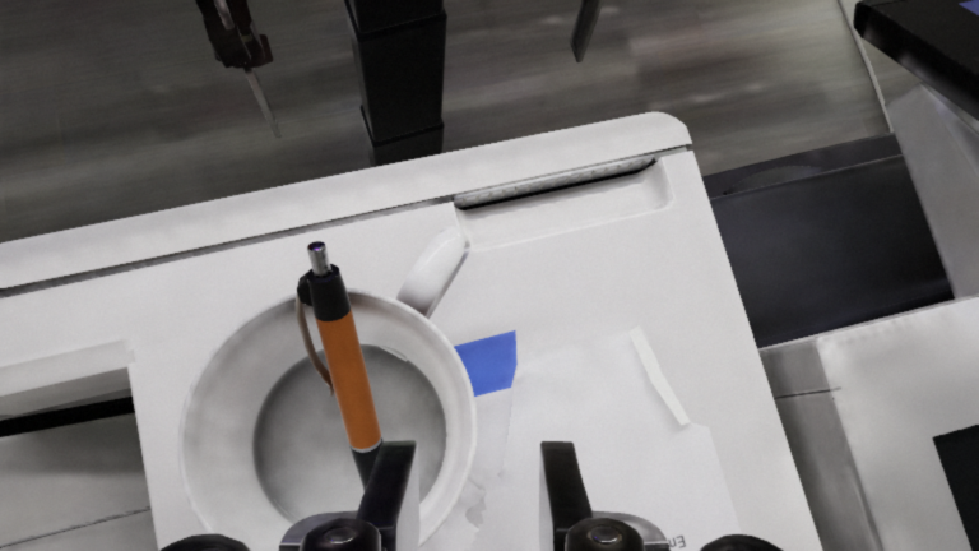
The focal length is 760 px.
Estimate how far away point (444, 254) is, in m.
0.260
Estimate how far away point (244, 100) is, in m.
1.393
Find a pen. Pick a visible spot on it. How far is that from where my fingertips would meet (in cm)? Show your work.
Where the fingertips would meet: pixel (477, 484), depth ≈ 16.1 cm
Pen: pixel (349, 373), depth ≈ 25.2 cm
Ahead = object depth − fingertip depth = 25.2 − 16.1 = 9.1 cm
Right of the fingertips ≈ -4.4 cm
Down from the fingertips ≈ -1.2 cm
Total distance = √(ahead² + right² + down²) = √(9.1² + (-4.4)² + (-1.2)²) = 10.2 cm
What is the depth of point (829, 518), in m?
0.363
